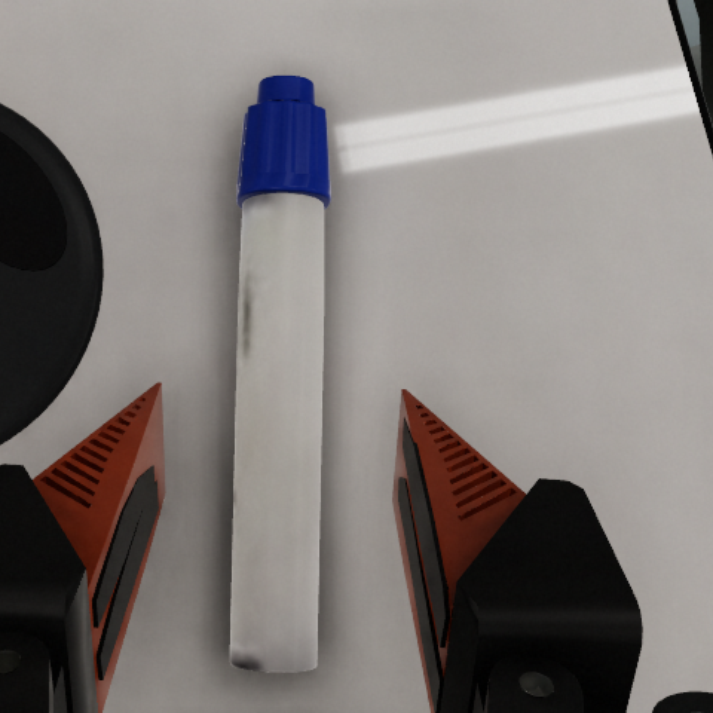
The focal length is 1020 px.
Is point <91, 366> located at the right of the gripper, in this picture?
No

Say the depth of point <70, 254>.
About 23.0 centimeters

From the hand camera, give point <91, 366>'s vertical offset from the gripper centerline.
Up by 0.1 centimeters

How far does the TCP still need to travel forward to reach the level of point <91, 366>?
About 3.2 centimeters

